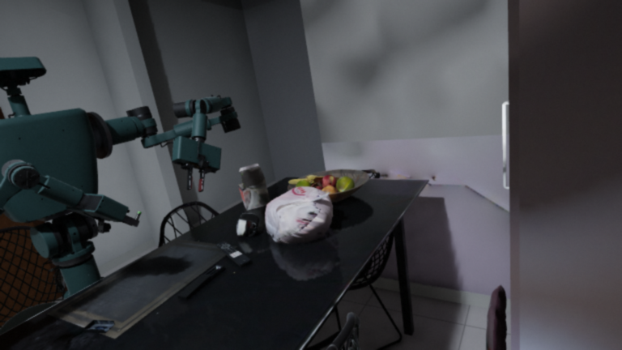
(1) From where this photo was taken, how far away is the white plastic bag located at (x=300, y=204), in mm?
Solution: 1156
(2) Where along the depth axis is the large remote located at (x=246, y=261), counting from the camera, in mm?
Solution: 1082
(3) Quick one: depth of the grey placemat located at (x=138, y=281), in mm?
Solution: 1094
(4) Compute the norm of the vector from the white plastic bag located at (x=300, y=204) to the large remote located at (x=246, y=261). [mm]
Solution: 245
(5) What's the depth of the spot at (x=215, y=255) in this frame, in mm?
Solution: 1183
